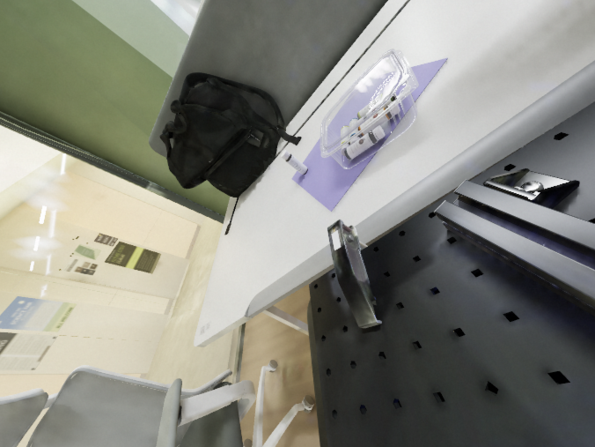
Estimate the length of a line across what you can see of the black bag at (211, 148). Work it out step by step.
Real size ≈ 48.4 cm
Edges: (182, 186), (258, 89)
Size in pixels = √((258 - 182)² + (186 - 89)²) = 123 px
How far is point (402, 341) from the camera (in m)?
0.153
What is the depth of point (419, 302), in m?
0.155
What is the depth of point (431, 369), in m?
0.134
